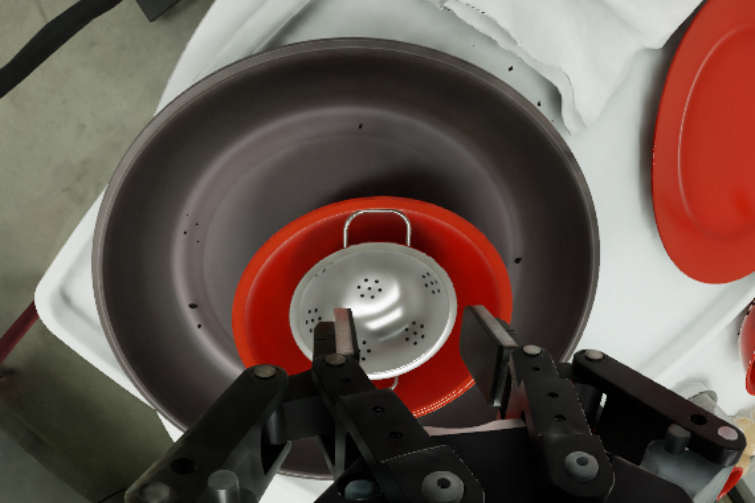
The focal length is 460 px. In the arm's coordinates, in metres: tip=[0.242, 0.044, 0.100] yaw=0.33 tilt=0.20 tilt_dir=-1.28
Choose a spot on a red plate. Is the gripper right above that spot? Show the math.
Red plate: at (715, 208)
Spot straight below the gripper: (375, 212)
Offset right in the picture ≈ 0.294 m
Offset up in the picture ≈ 0.005 m
Picture right, in the arm's axes = (cos(yaw), sin(yaw)) = (cos(0.33), sin(0.33)) = (0.946, 0.324)
Picture up, in the arm's axes = (-sin(yaw), cos(yaw)) = (-0.324, 0.946)
Move = offset right * picture right + offset up * picture up = 0.294 * (0.946, 0.324) + 0.005 * (-0.324, 0.946) = (0.277, 0.100) m
New position = tip + move = (0.242, 0.044) + (0.277, 0.100) = (0.519, 0.144) m
Distance to move = sqrt(0.277^2 + 0.100^2) = 0.294 m
Lined up (within 0.02 m)? 0.294 >= 0.02, so no
